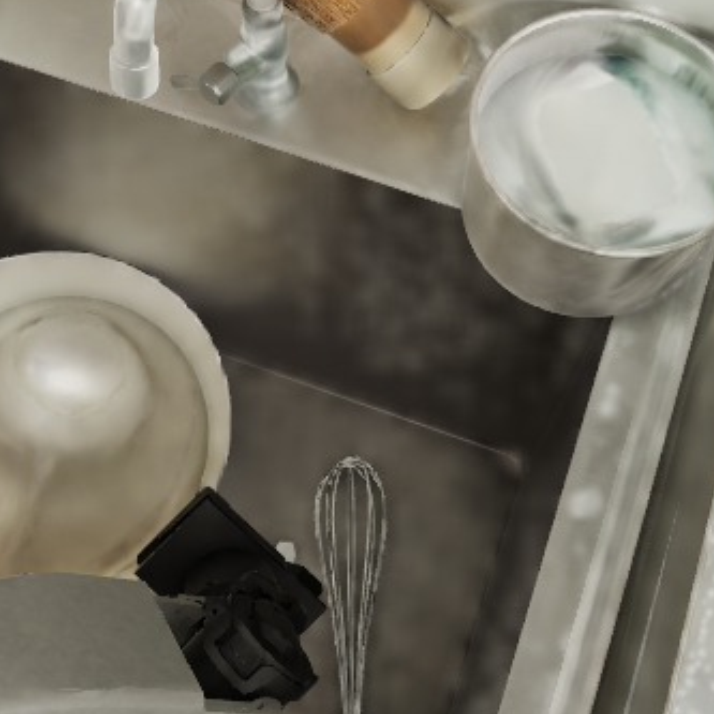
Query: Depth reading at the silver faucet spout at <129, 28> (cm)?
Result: 60.5 cm
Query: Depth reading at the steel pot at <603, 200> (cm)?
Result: 77.6 cm
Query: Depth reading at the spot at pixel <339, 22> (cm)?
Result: 79.8 cm
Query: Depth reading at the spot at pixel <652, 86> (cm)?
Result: 80.7 cm
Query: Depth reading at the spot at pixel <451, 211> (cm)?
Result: 84.8 cm
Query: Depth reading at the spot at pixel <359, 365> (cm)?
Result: 109.7 cm
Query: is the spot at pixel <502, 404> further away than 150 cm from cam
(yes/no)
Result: no
